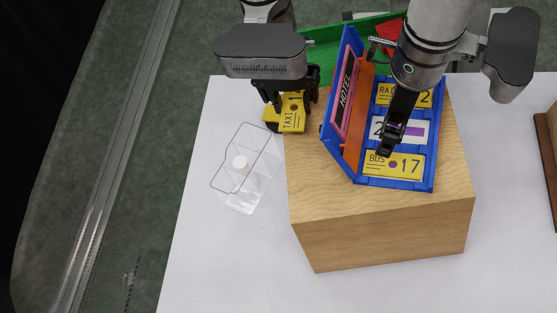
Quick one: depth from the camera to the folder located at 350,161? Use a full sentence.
The camera depth at the folder located at 350,161 is 73.6 cm.
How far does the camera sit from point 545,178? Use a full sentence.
The distance between the camera and point 545,178 comes out to 94.4 cm.
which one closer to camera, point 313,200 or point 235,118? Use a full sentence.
Of point 313,200 and point 235,118, the one in front from the camera's view is point 313,200.
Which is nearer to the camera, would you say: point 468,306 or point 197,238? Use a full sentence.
Of point 468,306 and point 197,238, the shallower in depth is point 468,306.
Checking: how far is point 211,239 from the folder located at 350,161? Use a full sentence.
The direct distance between point 211,239 and the folder located at 350,161 works out to 37.8 cm.
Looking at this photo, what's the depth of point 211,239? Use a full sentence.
As far as I can tell, point 211,239 is 101.9 cm from the camera.
